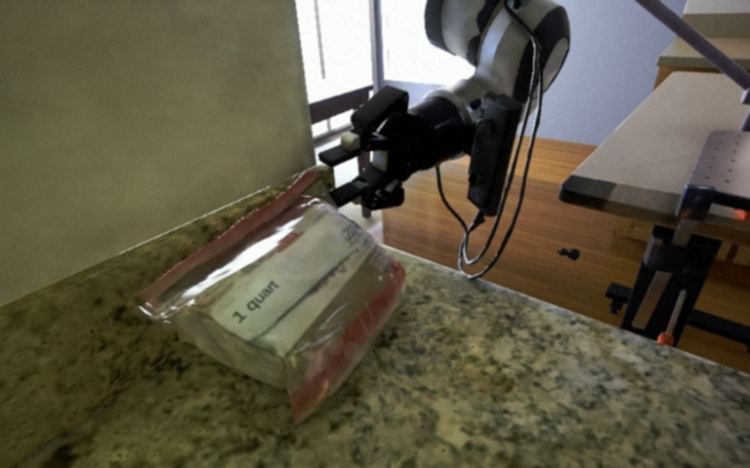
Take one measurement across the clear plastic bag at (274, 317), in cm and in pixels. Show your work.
Real size ≈ 17.1 cm
Opposite edges: (217, 360), (380, 240)
Size in the image = √((380 − 217)² + (360 − 240)²) = 202 px
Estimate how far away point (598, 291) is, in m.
1.805
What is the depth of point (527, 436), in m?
0.275
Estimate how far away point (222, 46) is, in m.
0.330
